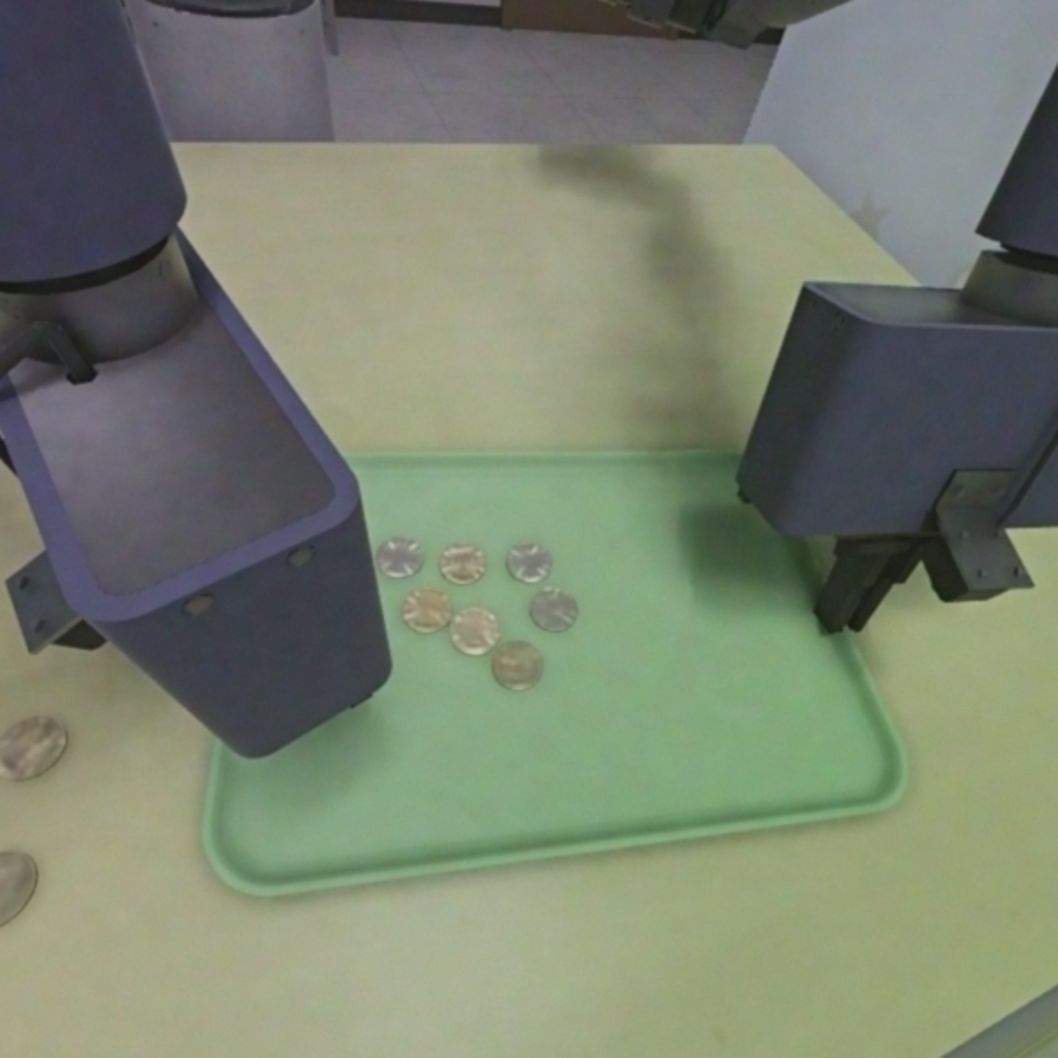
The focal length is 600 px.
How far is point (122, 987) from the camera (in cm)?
19.5
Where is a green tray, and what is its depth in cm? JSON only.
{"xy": [688, 654], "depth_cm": 29.1}
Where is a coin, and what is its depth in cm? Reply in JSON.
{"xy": [13, 763], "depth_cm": 22.4}
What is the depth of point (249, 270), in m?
0.416
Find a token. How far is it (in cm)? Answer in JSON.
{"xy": [480, 626], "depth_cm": 28.1}
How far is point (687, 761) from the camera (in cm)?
26.1
